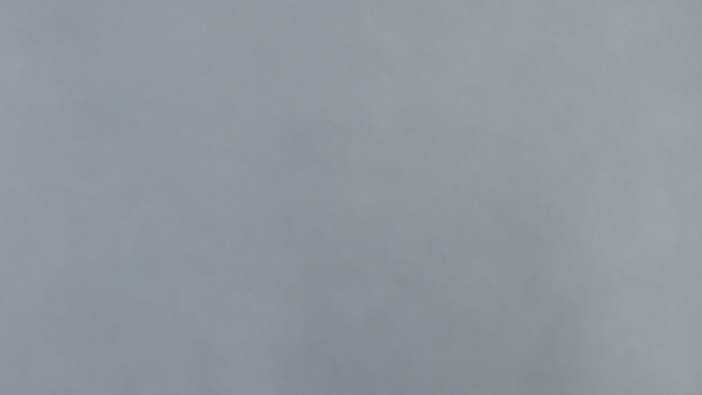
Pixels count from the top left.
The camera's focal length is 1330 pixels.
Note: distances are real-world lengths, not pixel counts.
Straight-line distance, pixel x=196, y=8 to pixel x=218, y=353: 54 millimetres.
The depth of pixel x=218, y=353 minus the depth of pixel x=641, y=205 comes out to -80 millimetres.
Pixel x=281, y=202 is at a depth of 197 millimetres.
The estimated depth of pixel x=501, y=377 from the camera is 214 millimetres.
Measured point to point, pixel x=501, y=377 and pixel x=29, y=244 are 83 millimetres apart.
